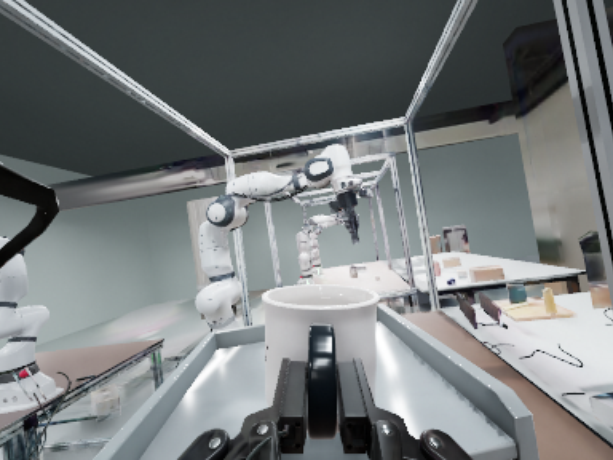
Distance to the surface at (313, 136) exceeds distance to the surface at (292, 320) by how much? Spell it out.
one thousand four hundred ninety-six millimetres
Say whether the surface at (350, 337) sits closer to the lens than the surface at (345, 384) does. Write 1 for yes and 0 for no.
0
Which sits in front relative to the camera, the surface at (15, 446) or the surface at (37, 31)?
the surface at (37, 31)
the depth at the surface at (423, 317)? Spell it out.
one thousand four hundred eighty millimetres
